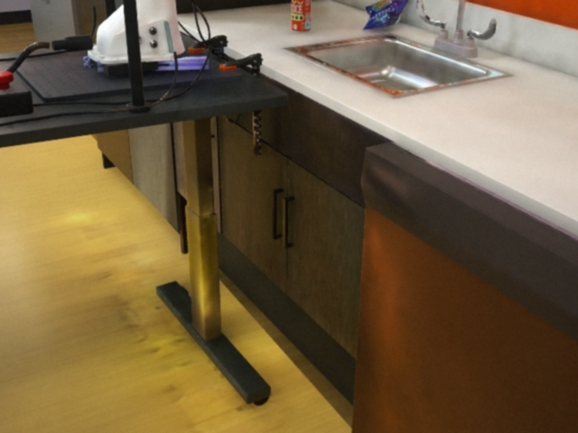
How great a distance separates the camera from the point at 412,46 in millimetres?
1982

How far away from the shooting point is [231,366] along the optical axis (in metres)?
2.017

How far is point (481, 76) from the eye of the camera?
1781 millimetres

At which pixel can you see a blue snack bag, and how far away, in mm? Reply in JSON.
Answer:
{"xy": [387, 18], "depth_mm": 2112}

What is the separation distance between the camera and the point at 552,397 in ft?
3.646

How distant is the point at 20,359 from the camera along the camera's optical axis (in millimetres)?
2132

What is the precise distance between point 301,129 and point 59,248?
1367 millimetres

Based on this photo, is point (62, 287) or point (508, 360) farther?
point (62, 287)

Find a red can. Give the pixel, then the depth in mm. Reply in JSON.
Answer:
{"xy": [300, 24], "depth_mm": 2077}

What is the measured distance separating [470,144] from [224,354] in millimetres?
1038

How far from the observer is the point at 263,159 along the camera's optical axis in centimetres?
190.8

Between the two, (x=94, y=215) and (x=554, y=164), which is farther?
(x=94, y=215)

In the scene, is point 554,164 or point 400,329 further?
point 400,329

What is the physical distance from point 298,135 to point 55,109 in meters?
0.550

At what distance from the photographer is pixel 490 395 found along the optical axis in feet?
4.060

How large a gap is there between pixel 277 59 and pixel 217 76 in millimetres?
207

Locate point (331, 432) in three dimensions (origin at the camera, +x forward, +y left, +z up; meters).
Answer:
(1.873, -0.110, -0.555)

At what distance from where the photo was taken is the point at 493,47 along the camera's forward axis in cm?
193.4

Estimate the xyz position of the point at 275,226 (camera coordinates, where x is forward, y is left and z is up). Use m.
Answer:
(1.883, 0.036, -0.027)
